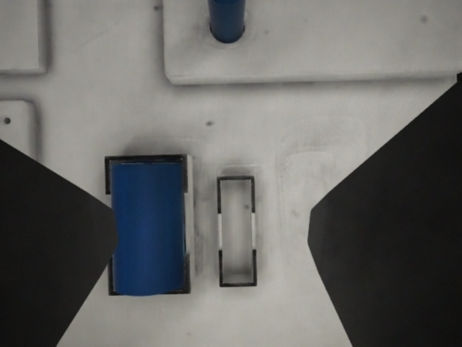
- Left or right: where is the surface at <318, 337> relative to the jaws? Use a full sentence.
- In the photo, the surface at <318, 337> is found to the right of the gripper.
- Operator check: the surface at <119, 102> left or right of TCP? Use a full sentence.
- The surface at <119, 102> lies to the gripper's left.
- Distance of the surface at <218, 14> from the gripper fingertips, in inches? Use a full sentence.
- The straight-line distance between the gripper tips and the surface at <218, 14> is 3.5 inches.
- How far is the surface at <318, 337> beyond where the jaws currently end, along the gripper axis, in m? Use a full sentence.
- Along the tool axis, the surface at <318, 337> sits beyond the tool tip by 0.044 meters.
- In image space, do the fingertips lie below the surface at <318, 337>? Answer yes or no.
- No.
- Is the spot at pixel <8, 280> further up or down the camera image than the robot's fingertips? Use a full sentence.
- The spot at pixel <8, 280> is further down in the camera image.
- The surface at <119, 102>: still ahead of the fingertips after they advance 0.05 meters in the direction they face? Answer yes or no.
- Yes.
